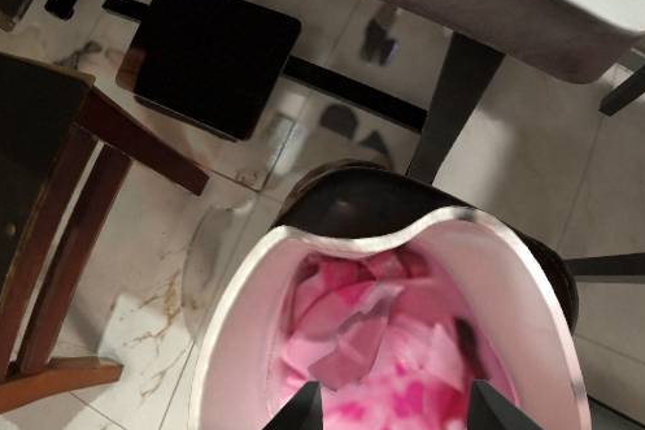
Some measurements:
[INFO] claw tip to the point at (483, 372) distance: 165 mm
[INFO] the crumpled pink scrap @ (352, 331) lateral side vs the fingertips: left
[INFO] required lateral move for the point at (489, 294): right
[INFO] the point at (413, 405) lateral side vs the fingertips: right
[INFO] depth to the crumpled pink scrap @ (352, 331): 306 mm
